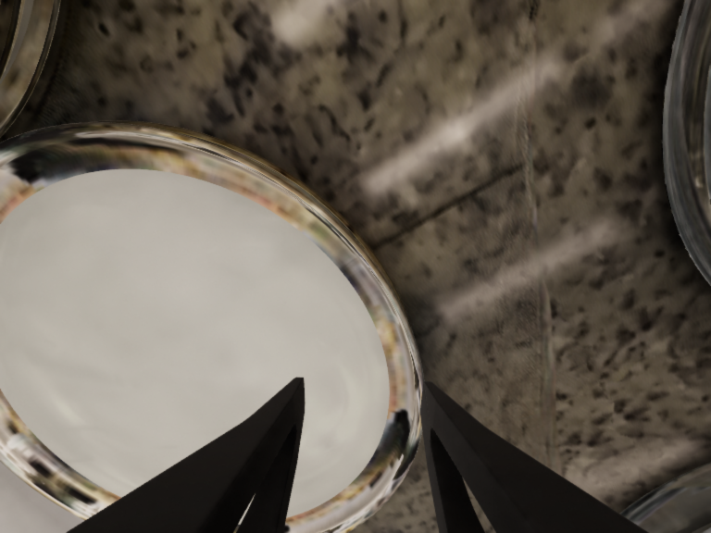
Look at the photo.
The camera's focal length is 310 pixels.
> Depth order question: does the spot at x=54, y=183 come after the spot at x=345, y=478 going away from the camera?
Nope
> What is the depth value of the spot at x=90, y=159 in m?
Roughly 0.175 m
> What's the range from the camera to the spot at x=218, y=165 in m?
Roughly 0.170 m
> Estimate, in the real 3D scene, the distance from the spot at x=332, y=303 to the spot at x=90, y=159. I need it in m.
Roughly 0.160 m
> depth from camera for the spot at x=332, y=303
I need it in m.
Roughly 0.193 m
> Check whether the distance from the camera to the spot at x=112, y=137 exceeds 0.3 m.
Nope
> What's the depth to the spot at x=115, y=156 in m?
Roughly 0.173 m
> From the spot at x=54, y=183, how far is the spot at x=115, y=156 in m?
Roughly 0.045 m
